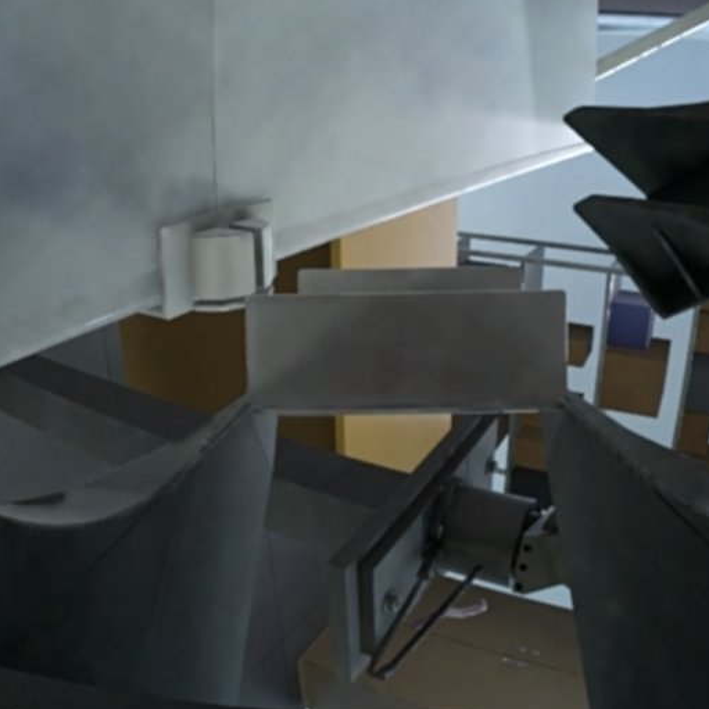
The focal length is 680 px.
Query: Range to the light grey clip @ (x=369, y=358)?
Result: 12.7cm
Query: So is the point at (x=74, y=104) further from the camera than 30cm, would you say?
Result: No
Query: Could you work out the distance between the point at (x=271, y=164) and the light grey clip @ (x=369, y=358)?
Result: 15.2cm
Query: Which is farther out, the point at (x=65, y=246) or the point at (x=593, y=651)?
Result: The point at (x=65, y=246)
